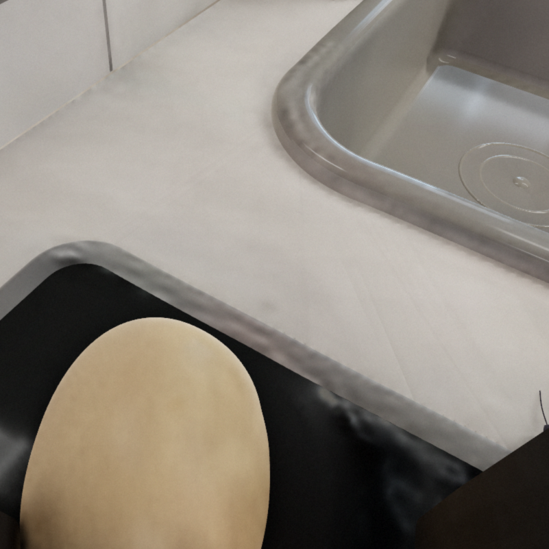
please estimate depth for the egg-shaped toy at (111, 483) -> ~67 millimetres
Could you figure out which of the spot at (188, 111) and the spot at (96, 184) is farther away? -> the spot at (188, 111)
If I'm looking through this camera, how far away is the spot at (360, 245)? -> ~146 millimetres
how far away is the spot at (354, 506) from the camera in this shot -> ~101 millimetres
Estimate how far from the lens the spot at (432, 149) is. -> ~280 millimetres
